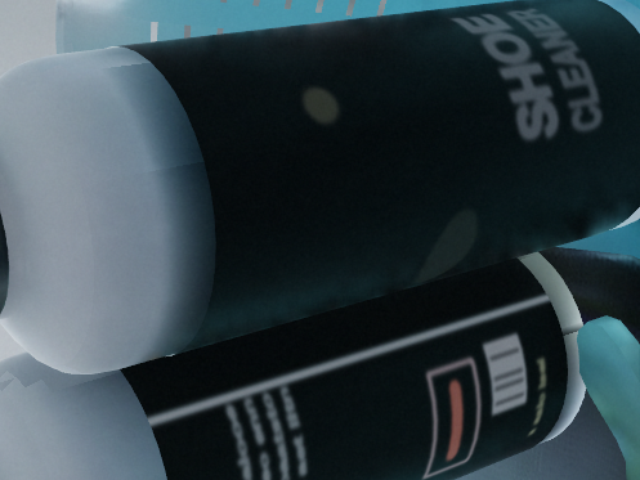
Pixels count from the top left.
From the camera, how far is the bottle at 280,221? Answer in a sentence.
In this image, the depth of the bottle at 280,221 is roughly 18.8 cm.

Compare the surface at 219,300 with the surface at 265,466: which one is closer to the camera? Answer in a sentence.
In the comparison between the surface at 219,300 and the surface at 265,466, the closer to the camera is the surface at 219,300.

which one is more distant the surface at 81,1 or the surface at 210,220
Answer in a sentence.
Comparing the surface at 210,220 and the surface at 81,1, the more distant object is the surface at 81,1.

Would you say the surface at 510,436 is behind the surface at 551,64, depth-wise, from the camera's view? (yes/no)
yes

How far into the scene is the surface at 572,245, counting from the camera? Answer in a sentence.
From where the picture was taken, the surface at 572,245 is about 28.3 cm away.

